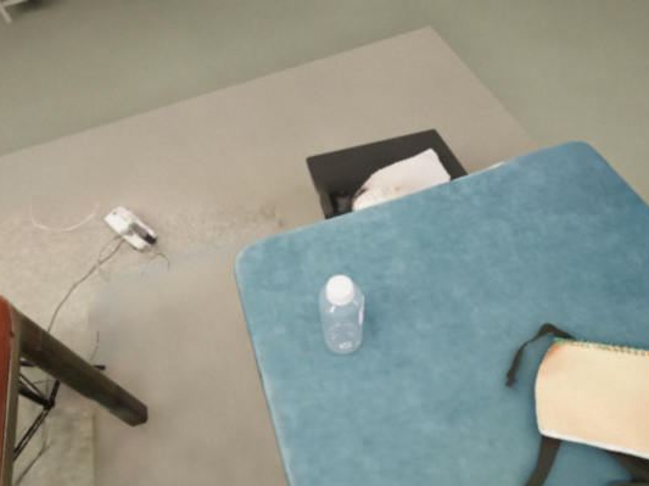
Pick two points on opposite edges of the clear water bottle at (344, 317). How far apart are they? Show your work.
Real size ≈ 5.6 cm
Endpoints: (320, 317), (362, 317)
Size in the image = 362 - 320 = 42 px
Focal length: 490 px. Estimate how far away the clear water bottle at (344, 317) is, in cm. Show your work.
Depth = focal length * real size / size in the image = 490 * 5.6 / 42 = 65.3 cm
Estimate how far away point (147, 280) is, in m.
1.838
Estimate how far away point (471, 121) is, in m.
2.135
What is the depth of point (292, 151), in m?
2.144
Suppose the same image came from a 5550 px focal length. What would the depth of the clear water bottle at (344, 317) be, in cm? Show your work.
Depth = focal length * real size / size in the image = 5550 * 5.6 / 42 = 740.0 cm
